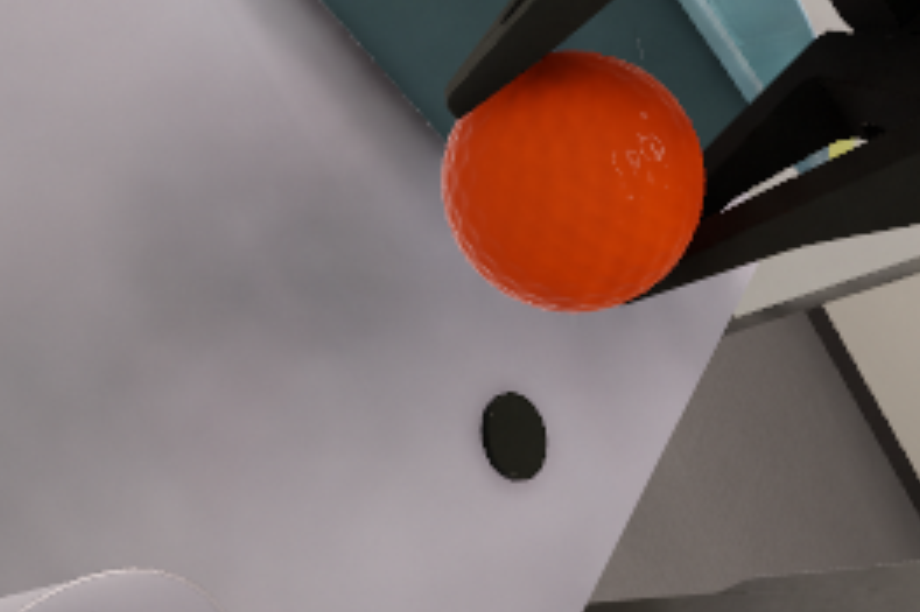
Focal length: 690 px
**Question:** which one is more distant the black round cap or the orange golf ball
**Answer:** The black round cap

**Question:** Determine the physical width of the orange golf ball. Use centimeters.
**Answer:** 4.0 cm

